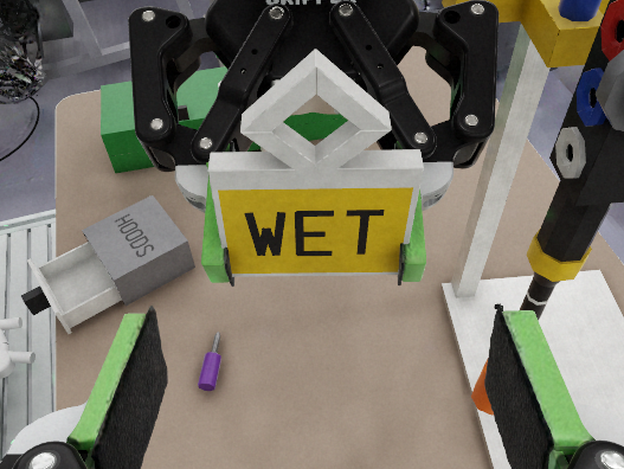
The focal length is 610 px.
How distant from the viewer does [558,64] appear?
295 millimetres

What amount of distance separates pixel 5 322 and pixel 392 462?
525mm

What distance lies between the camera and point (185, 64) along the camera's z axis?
24.1cm

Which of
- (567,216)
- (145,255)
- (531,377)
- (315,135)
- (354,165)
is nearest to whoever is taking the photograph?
(531,377)

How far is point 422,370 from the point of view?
59.3 centimetres

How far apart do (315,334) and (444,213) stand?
22.2 cm

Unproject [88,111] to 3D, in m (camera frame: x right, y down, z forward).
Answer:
(-0.321, -0.175, 0.857)

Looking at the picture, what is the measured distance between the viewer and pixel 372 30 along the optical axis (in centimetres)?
22.2

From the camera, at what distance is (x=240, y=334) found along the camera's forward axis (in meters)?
0.621

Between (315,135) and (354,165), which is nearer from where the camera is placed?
(354,165)

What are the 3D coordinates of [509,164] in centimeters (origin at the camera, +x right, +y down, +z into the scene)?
(15.8, -5.6, 48.8)

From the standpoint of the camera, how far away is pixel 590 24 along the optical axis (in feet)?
0.924

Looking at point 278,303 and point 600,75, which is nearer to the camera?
point 600,75

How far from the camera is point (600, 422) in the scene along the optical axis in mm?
117

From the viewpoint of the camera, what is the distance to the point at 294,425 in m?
0.559

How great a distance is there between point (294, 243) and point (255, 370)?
420mm

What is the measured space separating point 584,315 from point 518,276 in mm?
76
